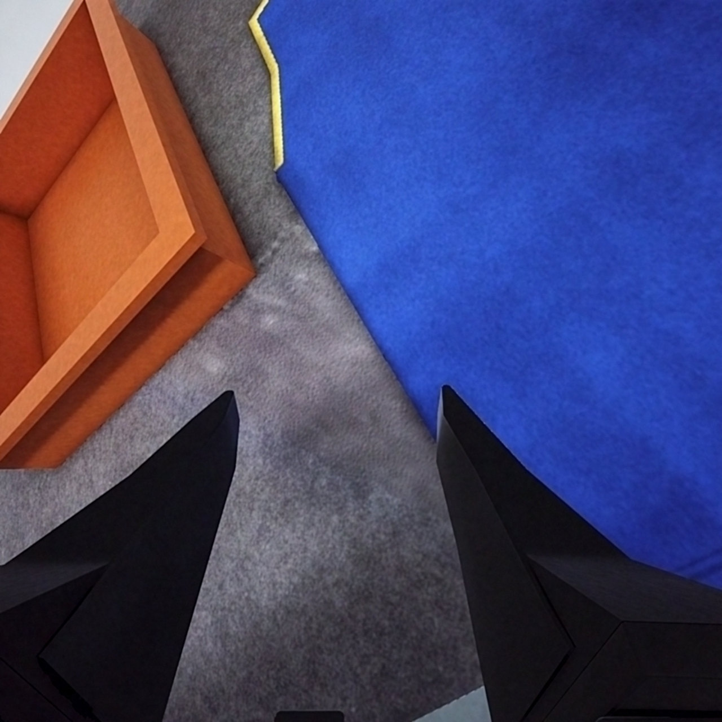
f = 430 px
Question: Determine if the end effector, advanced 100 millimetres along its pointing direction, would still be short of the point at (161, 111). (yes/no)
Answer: Yes

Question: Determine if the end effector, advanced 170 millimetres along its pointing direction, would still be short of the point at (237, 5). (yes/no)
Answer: Yes

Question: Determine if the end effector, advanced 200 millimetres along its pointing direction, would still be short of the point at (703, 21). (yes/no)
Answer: No

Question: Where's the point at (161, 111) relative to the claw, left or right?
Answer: Left

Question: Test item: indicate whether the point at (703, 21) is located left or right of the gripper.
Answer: Right

